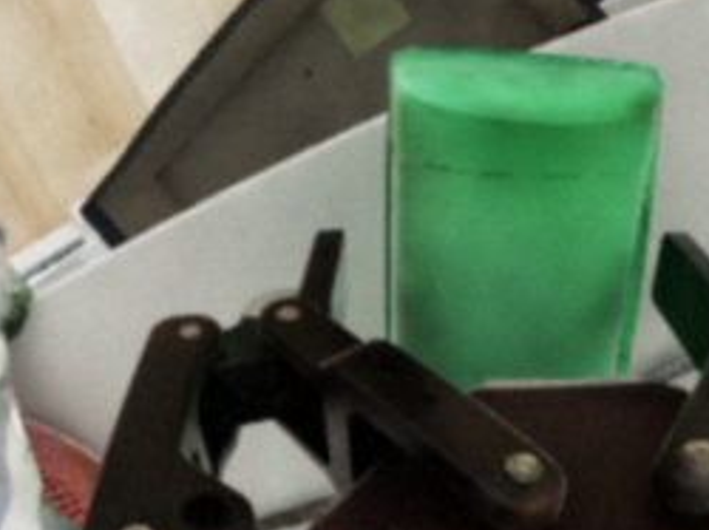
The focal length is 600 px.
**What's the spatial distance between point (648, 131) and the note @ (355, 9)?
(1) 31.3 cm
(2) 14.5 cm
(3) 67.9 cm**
1

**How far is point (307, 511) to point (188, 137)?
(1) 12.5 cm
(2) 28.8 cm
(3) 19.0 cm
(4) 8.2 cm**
2

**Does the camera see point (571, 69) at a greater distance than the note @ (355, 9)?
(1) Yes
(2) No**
2

